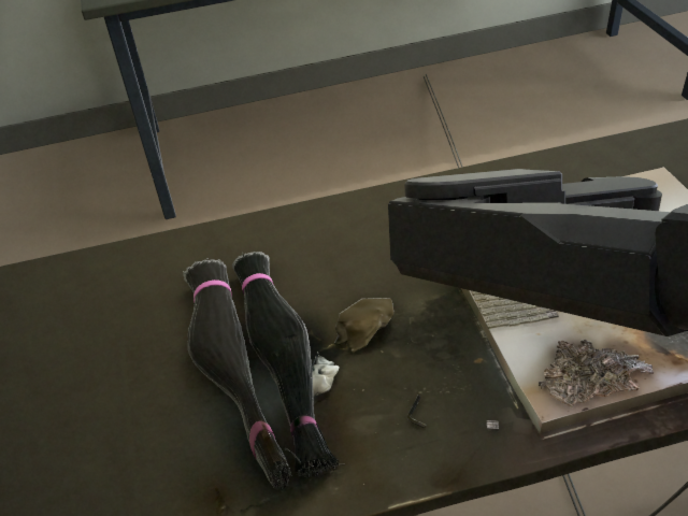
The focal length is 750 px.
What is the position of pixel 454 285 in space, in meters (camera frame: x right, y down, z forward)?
(0.110, 0.027, 0.749)

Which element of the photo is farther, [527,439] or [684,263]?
[527,439]

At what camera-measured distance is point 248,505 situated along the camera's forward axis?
3.101 feet

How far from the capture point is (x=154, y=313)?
1.200m

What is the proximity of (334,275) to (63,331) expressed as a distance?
0.438m

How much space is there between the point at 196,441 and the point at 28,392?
27.8 cm

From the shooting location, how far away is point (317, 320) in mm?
1165

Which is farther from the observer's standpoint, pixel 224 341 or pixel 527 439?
pixel 224 341

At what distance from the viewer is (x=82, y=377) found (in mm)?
1114

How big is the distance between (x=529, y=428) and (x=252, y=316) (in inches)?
16.75

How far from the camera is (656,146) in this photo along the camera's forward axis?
4.692 feet

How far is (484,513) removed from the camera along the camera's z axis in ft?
5.790

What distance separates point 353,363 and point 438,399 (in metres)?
0.136

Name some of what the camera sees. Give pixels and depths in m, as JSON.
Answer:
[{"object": "white scorched board", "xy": [526, 344], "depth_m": 1.071}]

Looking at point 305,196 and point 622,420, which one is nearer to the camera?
point 622,420

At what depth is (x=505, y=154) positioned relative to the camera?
2781mm

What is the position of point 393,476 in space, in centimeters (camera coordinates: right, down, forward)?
(6.4, 28.0, 96.1)

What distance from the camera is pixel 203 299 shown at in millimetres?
1139
